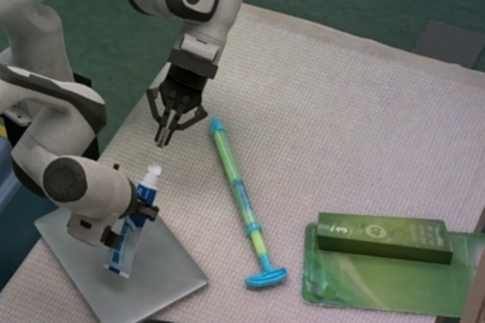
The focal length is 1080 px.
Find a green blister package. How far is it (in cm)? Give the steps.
Pixel: (334, 271)
Edge pixels: (388, 311), (396, 216)
Size in the image = √((396 − 388)² + (311 − 216)²) = 95 px
Actual size ≈ 18.2 cm
Depth = focal length × actual size / size in the image = 1080 × 18.2 / 95 = 206.9 cm
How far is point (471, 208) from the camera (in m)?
2.094
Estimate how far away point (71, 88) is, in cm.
169.7
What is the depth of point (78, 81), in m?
2.336
